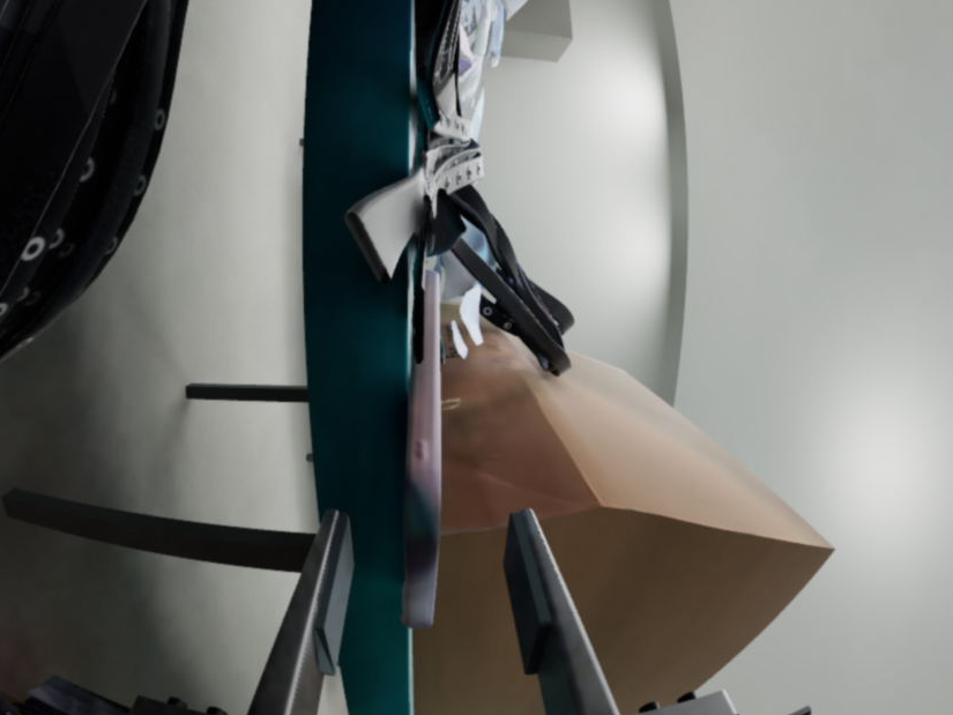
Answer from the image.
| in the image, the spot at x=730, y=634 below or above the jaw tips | Below. |
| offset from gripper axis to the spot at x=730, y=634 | Right: 11.6 in; down: 10.1 in. |
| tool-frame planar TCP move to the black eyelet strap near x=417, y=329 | Left: 0.1 in; up: 2.2 in. |
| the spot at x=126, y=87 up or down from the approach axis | Up. |
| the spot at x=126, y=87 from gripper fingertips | 7.8 in. |
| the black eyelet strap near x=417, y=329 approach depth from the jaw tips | 1.4 in. |
